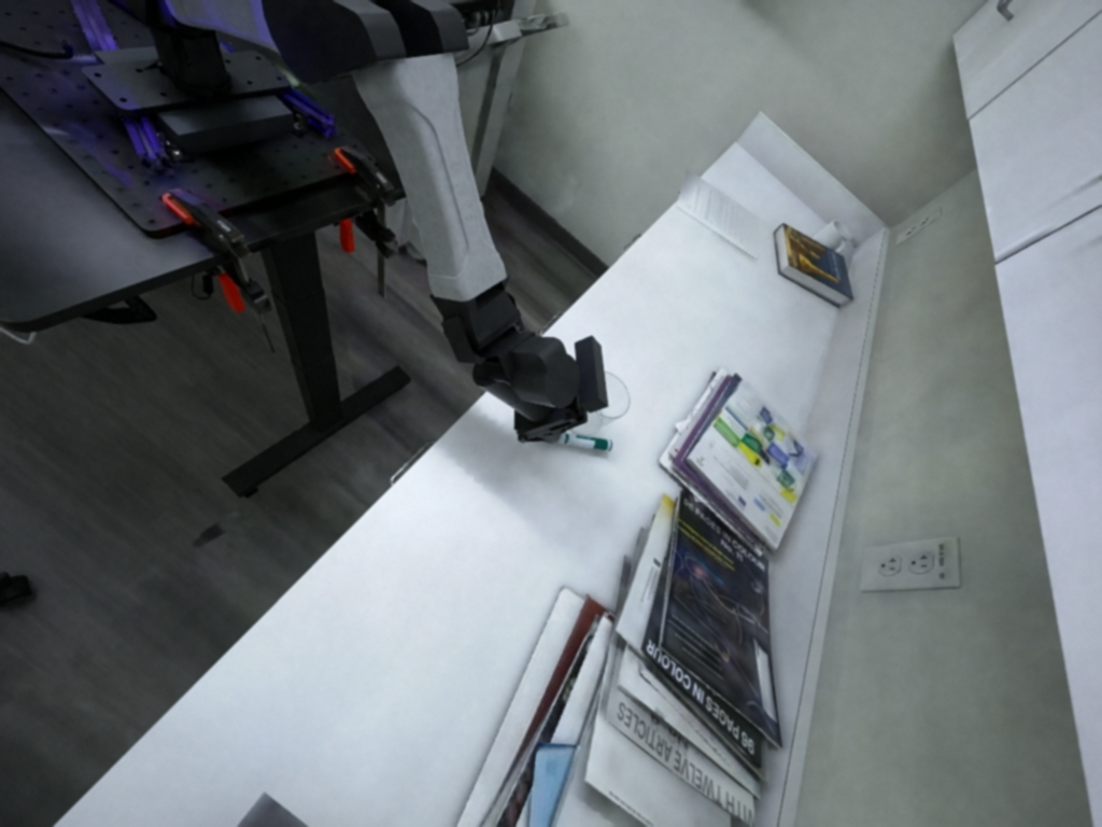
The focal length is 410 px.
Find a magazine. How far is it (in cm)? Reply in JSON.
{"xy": [637, 670], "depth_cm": 47.0}
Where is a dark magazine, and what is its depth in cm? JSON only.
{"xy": [695, 617], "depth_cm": 54.0}
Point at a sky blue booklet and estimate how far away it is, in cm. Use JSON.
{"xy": [552, 780], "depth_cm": 41.8}
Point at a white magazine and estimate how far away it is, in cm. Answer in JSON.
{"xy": [688, 765], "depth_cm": 44.9}
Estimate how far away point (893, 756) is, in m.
0.43
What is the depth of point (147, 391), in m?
1.20
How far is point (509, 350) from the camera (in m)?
0.42
